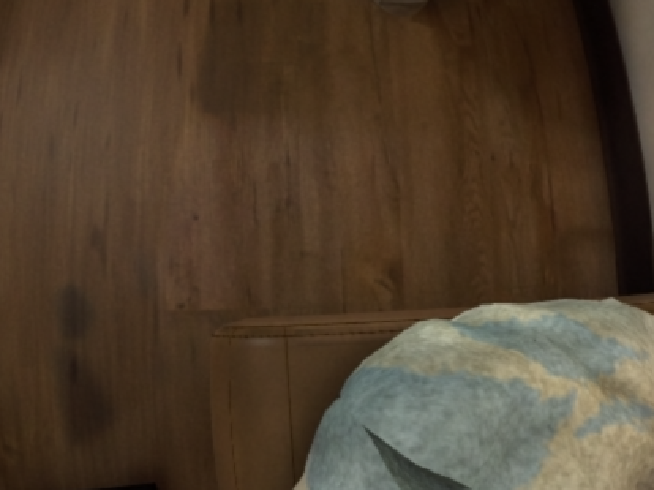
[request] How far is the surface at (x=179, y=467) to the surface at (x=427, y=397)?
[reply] 82.2cm.
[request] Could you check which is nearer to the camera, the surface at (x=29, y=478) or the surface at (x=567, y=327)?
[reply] The surface at (x=567, y=327).
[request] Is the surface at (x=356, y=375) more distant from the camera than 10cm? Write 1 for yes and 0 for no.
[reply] 1
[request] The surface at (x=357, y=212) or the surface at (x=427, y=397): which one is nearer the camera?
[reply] The surface at (x=427, y=397).
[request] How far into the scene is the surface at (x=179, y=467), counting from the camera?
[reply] 84.4cm.
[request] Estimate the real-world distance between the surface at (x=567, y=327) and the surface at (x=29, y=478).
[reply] 96.4cm.
